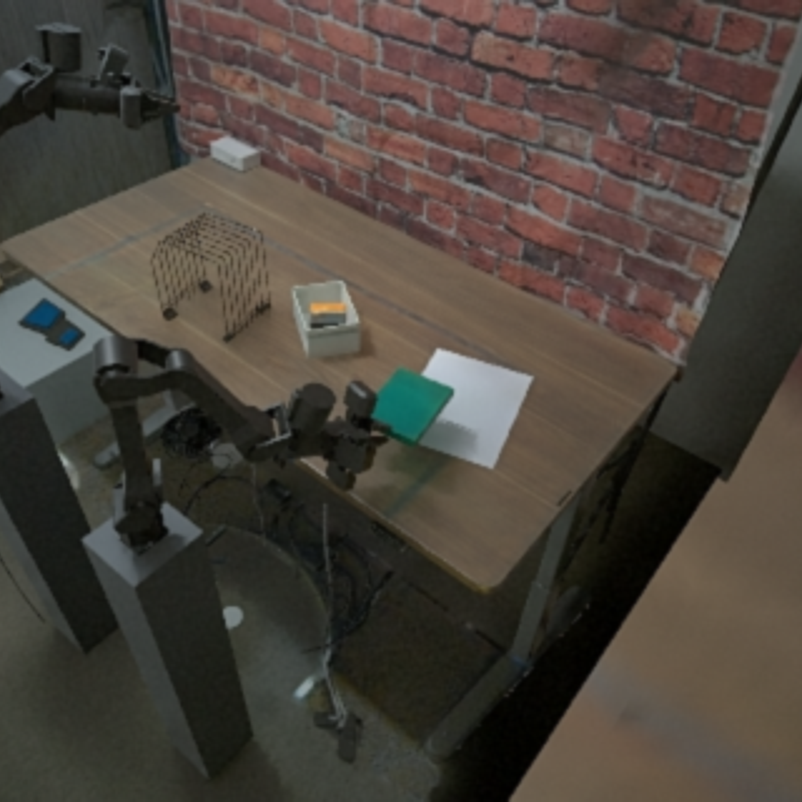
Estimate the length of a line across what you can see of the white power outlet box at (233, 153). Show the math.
Physical size ≈ 15.0 cm
Opposite edges: (212, 143), (257, 165)
Size in the image = sqrt((257 - 212)^2 + (165 - 143)^2) = 50 px
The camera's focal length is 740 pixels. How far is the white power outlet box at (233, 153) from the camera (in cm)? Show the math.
Depth = focal length * physical size / size in the image = 740 * 15.0 / 50 = 222.0 cm
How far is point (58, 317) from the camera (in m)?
2.52
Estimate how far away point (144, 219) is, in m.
1.94
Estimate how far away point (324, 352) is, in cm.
157.3
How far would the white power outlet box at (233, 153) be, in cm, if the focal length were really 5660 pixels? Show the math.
Depth = focal length * physical size / size in the image = 5660 * 15.0 / 50 = 1698.0 cm
